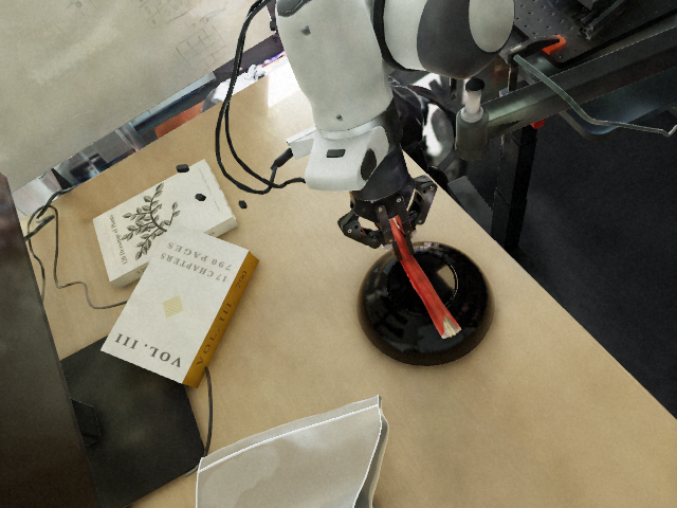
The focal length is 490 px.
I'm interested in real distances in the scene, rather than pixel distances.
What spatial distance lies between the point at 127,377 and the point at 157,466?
0.491 ft

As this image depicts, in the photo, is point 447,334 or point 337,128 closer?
point 337,128

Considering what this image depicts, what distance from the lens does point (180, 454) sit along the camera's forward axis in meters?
0.677

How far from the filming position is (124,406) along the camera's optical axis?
0.728 metres

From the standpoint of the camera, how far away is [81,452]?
473 mm

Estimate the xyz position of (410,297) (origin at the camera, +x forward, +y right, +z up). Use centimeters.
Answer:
(66.4, 9.9, -6.0)

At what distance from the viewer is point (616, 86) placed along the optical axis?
408 millimetres

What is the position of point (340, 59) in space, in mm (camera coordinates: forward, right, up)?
(439, 1, 176)

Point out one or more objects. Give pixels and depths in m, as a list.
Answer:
- white book [178,347]: 0.712 m

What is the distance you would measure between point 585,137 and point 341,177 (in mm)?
476

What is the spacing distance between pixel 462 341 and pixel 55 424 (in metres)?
0.479

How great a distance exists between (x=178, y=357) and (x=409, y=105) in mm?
1100

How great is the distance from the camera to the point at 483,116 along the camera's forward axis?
15.64 inches

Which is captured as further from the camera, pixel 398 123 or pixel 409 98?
pixel 409 98

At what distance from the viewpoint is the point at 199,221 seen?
0.850 meters

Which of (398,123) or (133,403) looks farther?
(133,403)

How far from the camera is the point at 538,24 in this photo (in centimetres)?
85.5

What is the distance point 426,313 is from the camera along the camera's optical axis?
64.6 cm
